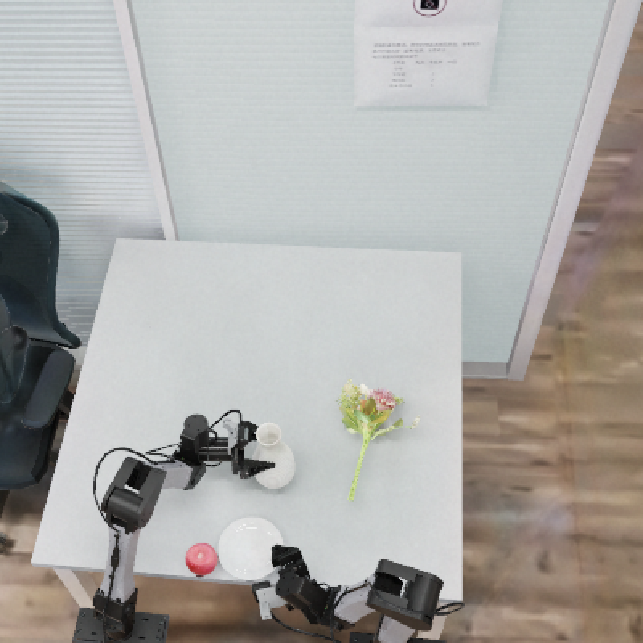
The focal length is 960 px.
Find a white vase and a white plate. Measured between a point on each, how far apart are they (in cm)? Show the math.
White vase: at (283, 470), depth ≈ 225.2 cm
White plate: at (254, 556), depth ≈ 225.4 cm
Gap in the image plane ≈ 21.5 cm
Depth gap = 225.4 - 225.2 = 0.2 cm
Straight-line distance = √(gap in the image plane² + depth gap²) = √(21.5² + 0.2²) = 21.5 cm
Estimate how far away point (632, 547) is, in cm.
297.7
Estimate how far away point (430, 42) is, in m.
2.214
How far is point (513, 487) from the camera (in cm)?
311.5
